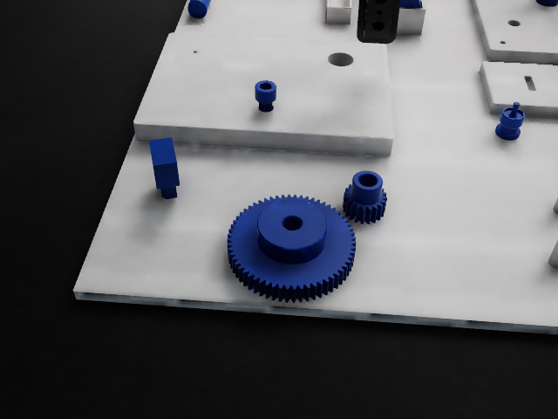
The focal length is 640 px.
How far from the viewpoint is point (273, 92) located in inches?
14.43

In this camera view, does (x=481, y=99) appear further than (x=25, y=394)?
Yes

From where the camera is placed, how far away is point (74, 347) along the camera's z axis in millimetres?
282

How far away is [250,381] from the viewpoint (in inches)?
10.66

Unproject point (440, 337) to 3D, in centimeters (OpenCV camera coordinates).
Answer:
(7.3, 5.8, 28.8)

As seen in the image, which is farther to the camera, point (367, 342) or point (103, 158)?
point (103, 158)

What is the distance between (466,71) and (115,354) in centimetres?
29.9

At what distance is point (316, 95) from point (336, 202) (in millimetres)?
82

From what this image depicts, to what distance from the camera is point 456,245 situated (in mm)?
320

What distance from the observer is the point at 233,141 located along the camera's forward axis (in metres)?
0.369

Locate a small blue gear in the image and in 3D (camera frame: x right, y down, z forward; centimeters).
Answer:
(371, 206), at (4.7, -0.2, 32.4)

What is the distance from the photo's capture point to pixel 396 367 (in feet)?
0.907

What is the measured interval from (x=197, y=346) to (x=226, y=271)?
0.133 ft

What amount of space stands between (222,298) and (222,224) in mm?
48

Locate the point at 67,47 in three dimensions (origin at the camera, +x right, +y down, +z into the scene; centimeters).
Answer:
(-15.4, -11.8, 46.2)

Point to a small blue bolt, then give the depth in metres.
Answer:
(268, 89), 0.366 metres

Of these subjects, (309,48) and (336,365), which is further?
(309,48)

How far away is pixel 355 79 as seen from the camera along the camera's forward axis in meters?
0.401

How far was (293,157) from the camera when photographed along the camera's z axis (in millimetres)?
367
